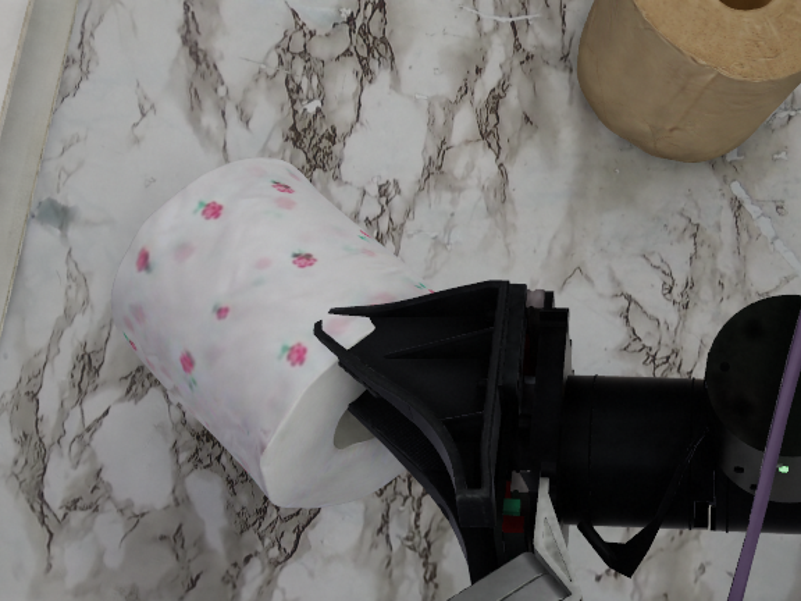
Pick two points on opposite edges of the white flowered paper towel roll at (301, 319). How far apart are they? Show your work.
True span: about 10.5 cm
Edges: (196, 417), (382, 245)
Span in the image = sqrt((382 - 196)^2 + (417 - 245)^2) = 253 px
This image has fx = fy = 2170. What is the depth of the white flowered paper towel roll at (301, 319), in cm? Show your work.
Distance from the camera = focal length * true span / span in the image = 2170 * 10.5 / 253 = 90.1 cm
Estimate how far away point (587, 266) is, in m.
1.112
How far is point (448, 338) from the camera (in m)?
0.829
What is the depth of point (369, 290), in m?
0.868
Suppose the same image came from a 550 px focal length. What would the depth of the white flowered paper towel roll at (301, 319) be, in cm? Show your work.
Distance from the camera = focal length * true span / span in the image = 550 * 10.5 / 253 = 22.8 cm
